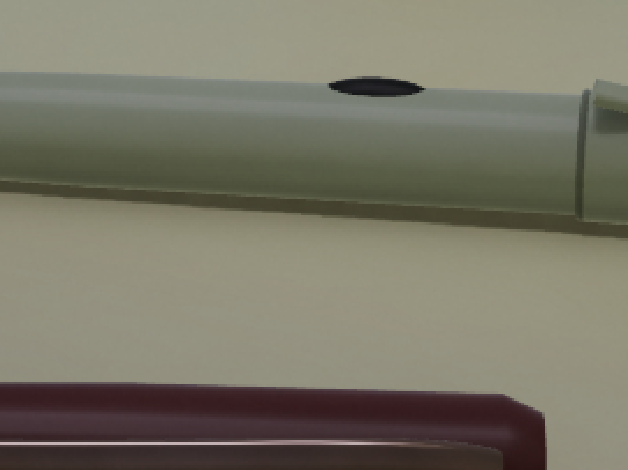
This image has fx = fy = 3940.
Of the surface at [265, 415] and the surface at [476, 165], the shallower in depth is the surface at [265, 415].
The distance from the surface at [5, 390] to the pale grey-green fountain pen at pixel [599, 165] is 10.7 cm.
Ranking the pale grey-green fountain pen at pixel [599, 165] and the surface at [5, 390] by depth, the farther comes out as the pale grey-green fountain pen at pixel [599, 165].
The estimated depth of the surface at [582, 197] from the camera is 38.9 cm.
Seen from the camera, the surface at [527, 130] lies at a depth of 38.9 cm.
